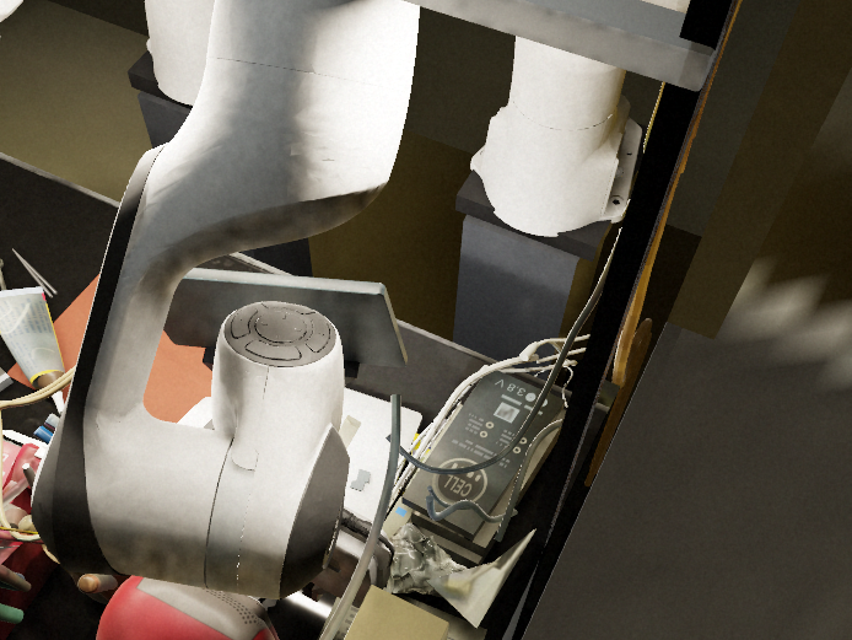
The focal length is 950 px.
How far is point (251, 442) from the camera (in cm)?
55.1
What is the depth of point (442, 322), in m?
1.954
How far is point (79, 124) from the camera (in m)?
2.265
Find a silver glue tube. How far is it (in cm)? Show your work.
Position in the image: (38, 345)
Endpoints: (6, 343), (51, 318)
Span in the image = sqrt((51 - 6)**2 + (343 - 318)**2) = 51 px
Real span ~ 5.7 cm
Distance from the camera = focal length * real span / span in the image = 950 * 5.7 / 51 = 106.2 cm
